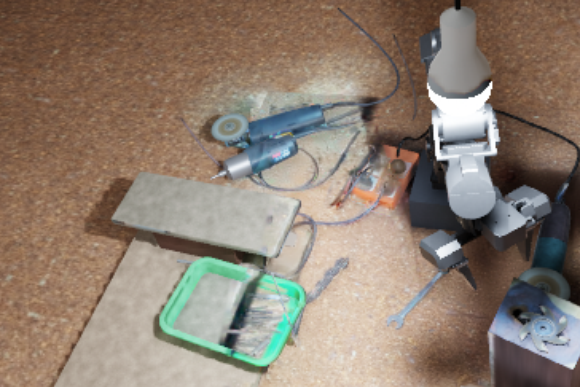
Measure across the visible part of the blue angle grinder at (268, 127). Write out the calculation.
True size: about 27.4 cm
Opposite edges: (212, 134), (324, 121)
Size in pixels = sqrt((324 - 212)^2 + (134 - 121)^2) = 113 px
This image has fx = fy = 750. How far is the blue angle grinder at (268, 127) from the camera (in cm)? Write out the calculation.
Depth = focal length * true size / size in pixels = 750 * 27.4 / 113 = 181.9 cm
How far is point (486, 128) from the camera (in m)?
0.99
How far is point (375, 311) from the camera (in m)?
1.49
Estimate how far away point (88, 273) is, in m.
1.71
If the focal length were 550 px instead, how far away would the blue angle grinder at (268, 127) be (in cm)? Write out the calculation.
Depth = focal length * true size / size in pixels = 550 * 27.4 / 113 = 133.4 cm
